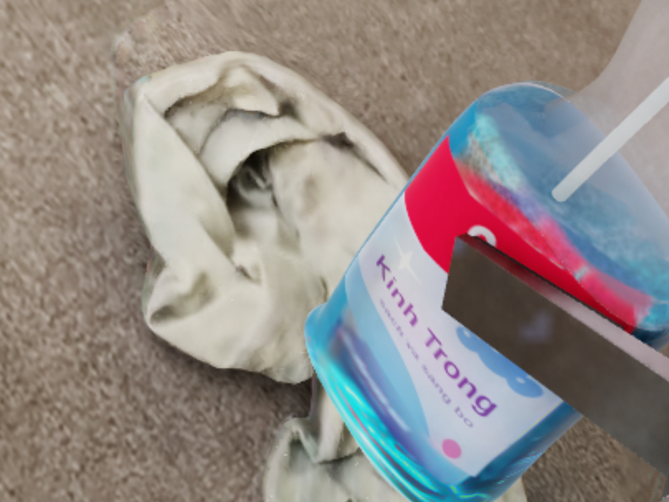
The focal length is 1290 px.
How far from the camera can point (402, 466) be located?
394 millimetres

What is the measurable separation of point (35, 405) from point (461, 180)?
0.691 ft

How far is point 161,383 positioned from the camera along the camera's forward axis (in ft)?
1.672

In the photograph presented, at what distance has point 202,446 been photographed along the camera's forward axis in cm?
50.1

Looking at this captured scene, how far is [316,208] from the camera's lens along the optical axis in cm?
55.3

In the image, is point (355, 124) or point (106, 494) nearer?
point (106, 494)

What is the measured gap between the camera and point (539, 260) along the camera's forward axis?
1.081ft

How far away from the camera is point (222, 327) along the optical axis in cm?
51.0

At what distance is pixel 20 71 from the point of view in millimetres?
573

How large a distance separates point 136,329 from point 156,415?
39 mm

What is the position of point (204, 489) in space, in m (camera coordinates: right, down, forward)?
(-0.050, 0.091, 0.490)

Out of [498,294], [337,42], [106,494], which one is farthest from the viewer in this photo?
[337,42]

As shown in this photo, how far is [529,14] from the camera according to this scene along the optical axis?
2.627 feet

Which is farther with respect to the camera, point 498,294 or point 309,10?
point 309,10

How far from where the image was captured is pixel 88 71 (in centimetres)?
59.3

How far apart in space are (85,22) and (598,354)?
37.7 centimetres

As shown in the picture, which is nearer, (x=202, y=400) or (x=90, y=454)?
(x=90, y=454)

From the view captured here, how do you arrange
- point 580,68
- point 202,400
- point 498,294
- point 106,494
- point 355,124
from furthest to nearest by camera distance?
1. point 580,68
2. point 355,124
3. point 202,400
4. point 106,494
5. point 498,294

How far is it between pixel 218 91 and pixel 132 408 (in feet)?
0.478

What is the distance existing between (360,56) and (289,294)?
0.223m

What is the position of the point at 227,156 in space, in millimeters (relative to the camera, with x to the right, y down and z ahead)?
(-46, -41, 552)

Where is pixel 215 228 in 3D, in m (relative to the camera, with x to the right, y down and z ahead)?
(-0.048, -0.009, 0.523)

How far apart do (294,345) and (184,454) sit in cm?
6.1
